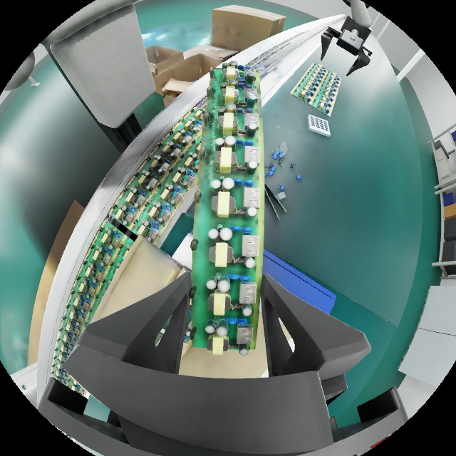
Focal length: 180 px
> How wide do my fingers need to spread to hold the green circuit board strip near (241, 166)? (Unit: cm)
4.6
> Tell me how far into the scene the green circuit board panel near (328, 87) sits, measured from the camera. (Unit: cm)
30.1
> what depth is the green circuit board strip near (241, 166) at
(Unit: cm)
11.6
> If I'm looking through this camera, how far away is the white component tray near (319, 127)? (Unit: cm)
27.4
